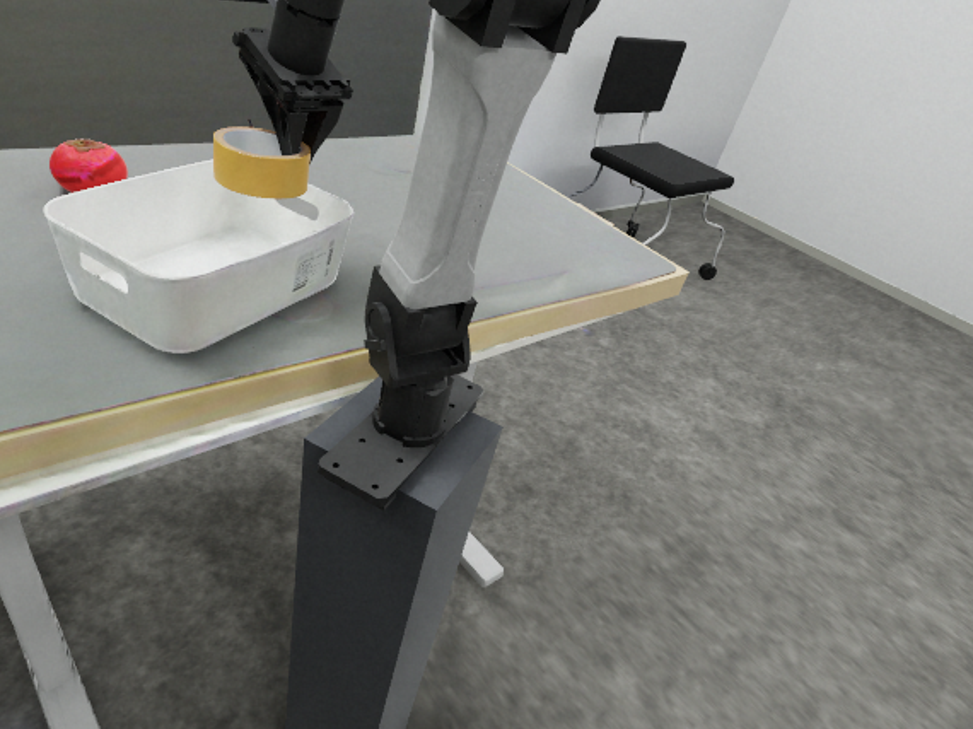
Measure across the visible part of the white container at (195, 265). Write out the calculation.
Physical span ≈ 31.2 cm
Edges: (71, 287), (352, 217)
Apparent span = √((352 − 71)² + (287 − 217)²) = 290 px
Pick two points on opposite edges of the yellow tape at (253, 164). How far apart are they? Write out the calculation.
Physical span ≈ 9.2 cm
Edges: (213, 158), (308, 167)
Apparent span = √((308 − 213)² + (167 − 158)²) = 95 px
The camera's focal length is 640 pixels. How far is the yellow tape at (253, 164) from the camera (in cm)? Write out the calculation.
Depth = focal length × physical span / apparent span = 640 × 9.2 / 95 = 62.0 cm
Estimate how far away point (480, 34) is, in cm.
36.2
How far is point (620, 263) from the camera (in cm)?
100.8
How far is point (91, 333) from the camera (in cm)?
64.0
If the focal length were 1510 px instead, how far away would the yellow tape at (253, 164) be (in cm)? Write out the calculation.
Depth = focal length × physical span / apparent span = 1510 × 9.2 / 95 = 146.2 cm
